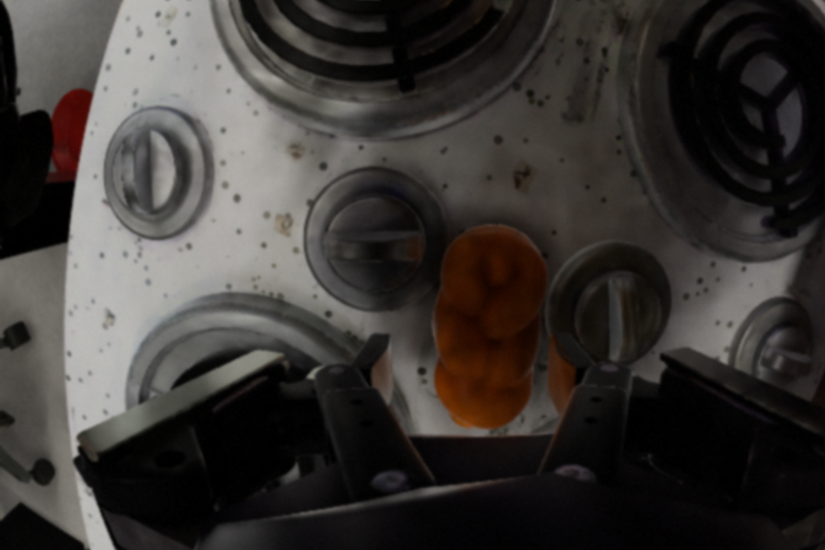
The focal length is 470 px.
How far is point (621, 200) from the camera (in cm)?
17.4
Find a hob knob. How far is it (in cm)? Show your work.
Location: (601, 323)
Edge pixels: (586, 347), (649, 283)
Size in the image = √((649 − 586)² + (347 − 283)²) = 90 px
True size ≈ 3.4 cm
Distance from the camera = focal length × true size / size in the image = 470 × 3.4 / 90 = 17.8 cm
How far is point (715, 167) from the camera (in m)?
0.16
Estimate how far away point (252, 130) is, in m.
0.16
